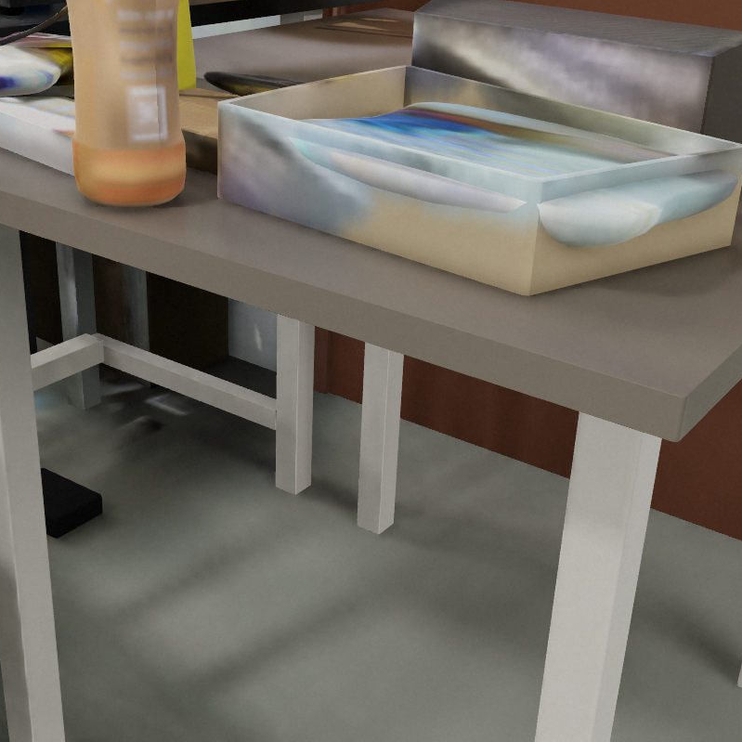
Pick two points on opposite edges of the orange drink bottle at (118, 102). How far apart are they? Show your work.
Physical size ≈ 5.8 cm
Opposite edges: (75, 104), (179, 100)
Size in the image = sqrt((179 - 75)^2 + (104 - 100)^2) = 104 px
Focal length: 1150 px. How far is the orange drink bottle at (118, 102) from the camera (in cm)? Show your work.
Depth = focal length * physical size / size in the image = 1150 * 5.8 / 104 = 64.1 cm
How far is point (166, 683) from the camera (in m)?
1.34
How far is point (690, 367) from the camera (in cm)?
51.6
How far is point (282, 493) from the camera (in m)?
1.74
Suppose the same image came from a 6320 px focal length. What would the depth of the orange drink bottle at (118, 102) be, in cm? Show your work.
Depth = focal length * physical size / size in the image = 6320 * 5.8 / 104 = 352.5 cm
